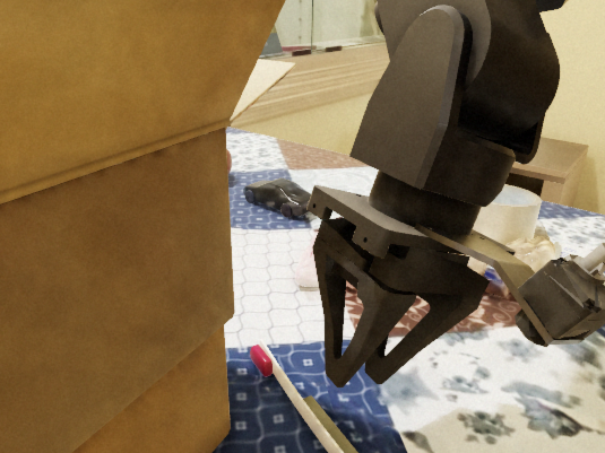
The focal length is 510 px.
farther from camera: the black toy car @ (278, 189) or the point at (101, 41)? The black toy car @ (278, 189)
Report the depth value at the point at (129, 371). About 21.5 cm
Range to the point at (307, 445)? About 31.3 cm
